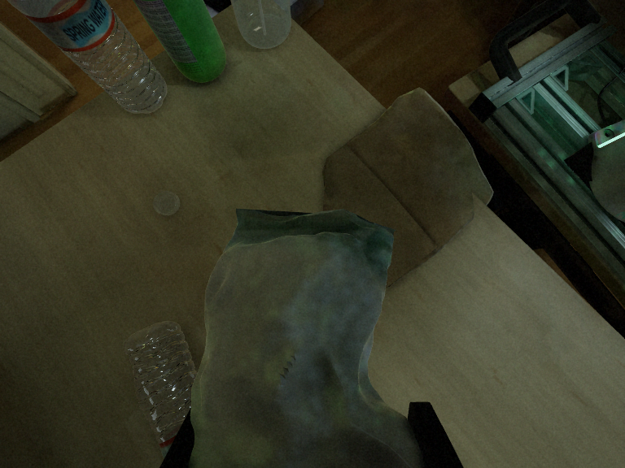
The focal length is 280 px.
The estimated distance from pixel column 349, row 240 to the clear plastic bottle located at column 111, row 58 is 0.327 metres.
From the camera's viewpoint, the closer of the clear plastic bottle located at column 111, row 58 and the closet door located at column 30, row 93 is the clear plastic bottle.
The vector from the green bottle located at column 189, row 18 to the translucent bottle cap located at column 164, row 202 has a length of 0.200 metres.
Going straight from pixel column 132, row 439 to the brown paper bag located at column 394, row 154 covers 0.427 metres.
